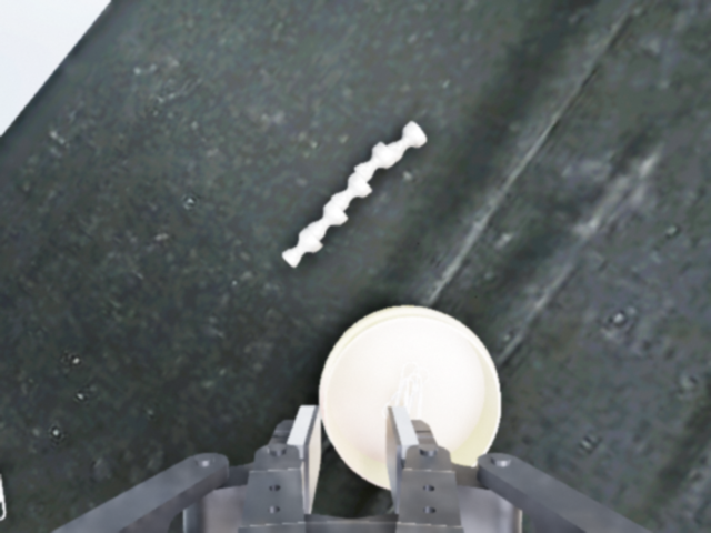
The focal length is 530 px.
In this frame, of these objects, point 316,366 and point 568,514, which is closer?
point 568,514

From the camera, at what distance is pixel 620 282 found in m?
0.237

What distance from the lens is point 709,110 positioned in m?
0.234

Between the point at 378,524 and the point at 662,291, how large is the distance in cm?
18.6

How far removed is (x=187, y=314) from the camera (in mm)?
237

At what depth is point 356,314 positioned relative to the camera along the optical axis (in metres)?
0.237

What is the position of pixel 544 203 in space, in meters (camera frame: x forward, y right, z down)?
(0.235, 0.083, -0.028)

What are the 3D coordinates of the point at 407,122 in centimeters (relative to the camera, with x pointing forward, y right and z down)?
(23.4, 2.3, -6.3)

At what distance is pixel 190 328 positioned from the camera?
23.7 cm

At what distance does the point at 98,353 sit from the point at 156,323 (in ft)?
0.095

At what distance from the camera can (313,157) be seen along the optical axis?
0.234 m

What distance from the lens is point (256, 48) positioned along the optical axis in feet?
0.762

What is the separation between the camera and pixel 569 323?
0.778ft

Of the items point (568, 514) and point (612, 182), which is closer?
point (568, 514)

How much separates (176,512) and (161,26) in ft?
0.653

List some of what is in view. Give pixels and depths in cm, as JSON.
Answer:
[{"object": "knobbly rod", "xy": [412, 131], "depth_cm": 22.4}]

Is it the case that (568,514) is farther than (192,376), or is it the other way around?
(192,376)

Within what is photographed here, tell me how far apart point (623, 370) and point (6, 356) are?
0.901ft
